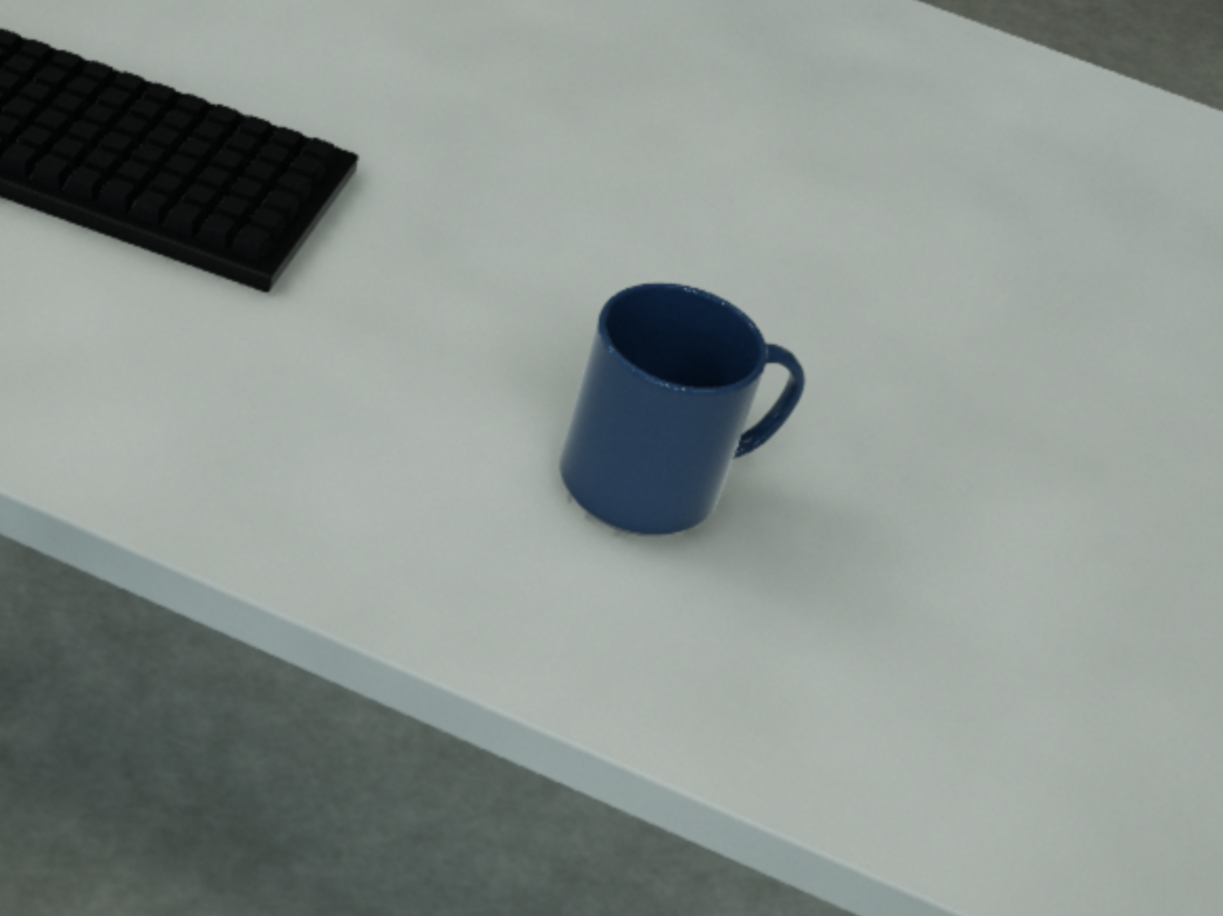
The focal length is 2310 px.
How wide is the desk mug, so I know how far to open the claw?
The physical width of the desk mug comes out to 12.0 cm.

Estimate the distance between the camera and the desk mug.
Measured from the camera, the desk mug is 105.7 cm away.

